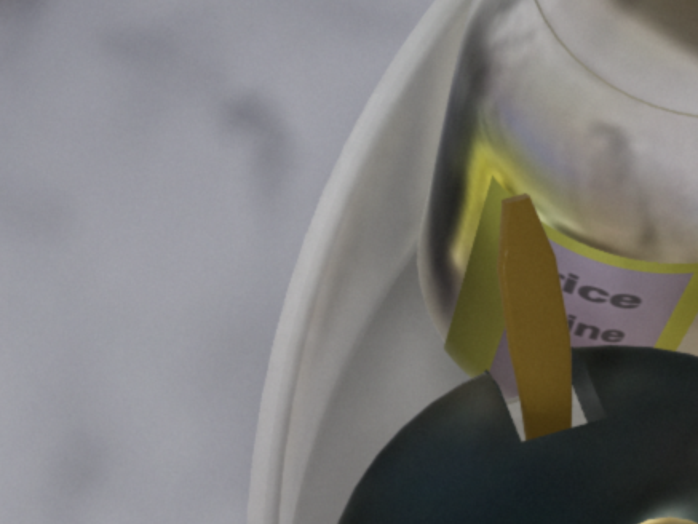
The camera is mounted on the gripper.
the seasoning spoon @ x=531, y=355 or pixel x=380, y=393 in front - The seasoning spoon @ x=531, y=355.
pixel x=630, y=141 to the seasoning spoon @ x=531, y=355 dist - 31 mm.
sensor-to-pixel x=671, y=254 distance - 273 mm.
pixel x=599, y=194 distance from lens - 265 mm.
distance camera to pixel x=417, y=72 - 283 mm.
distance camera to pixel x=630, y=141 - 257 mm.
pixel x=668, y=408 depth value - 248 mm.
camera depth of pixel x=582, y=85 - 255 mm.
